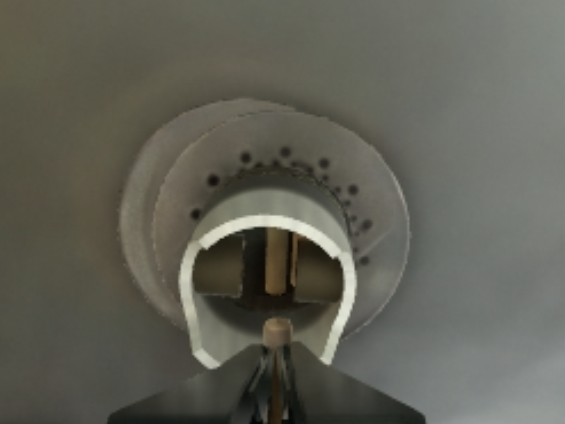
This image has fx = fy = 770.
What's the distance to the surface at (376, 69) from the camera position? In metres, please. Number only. 0.269
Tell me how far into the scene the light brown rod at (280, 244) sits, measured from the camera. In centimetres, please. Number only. 26.5
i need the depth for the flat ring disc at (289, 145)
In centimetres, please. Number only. 27.5
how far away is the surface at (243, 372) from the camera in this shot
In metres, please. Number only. 0.165
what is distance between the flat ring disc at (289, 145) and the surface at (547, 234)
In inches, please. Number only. 4.1
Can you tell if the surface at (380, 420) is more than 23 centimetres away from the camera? no
